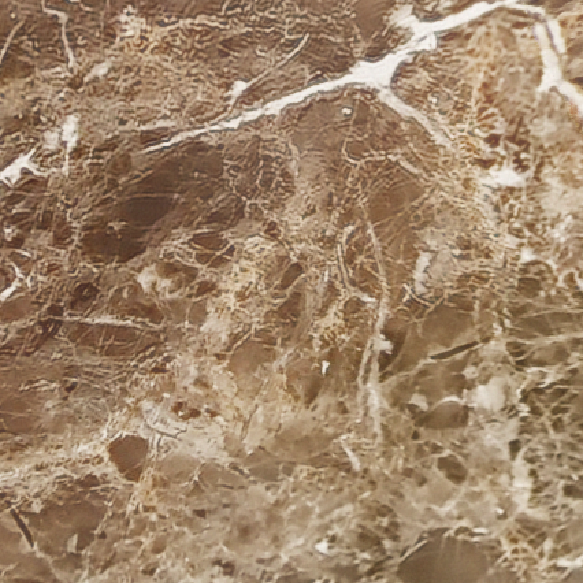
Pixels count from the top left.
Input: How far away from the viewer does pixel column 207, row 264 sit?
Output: 30.2 centimeters
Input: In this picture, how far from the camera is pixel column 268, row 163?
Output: 30.6 centimeters
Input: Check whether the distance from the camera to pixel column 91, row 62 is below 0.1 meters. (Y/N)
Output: N
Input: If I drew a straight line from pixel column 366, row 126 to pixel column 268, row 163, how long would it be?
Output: 4.2 centimeters
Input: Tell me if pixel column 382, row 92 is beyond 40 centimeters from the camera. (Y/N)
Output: N
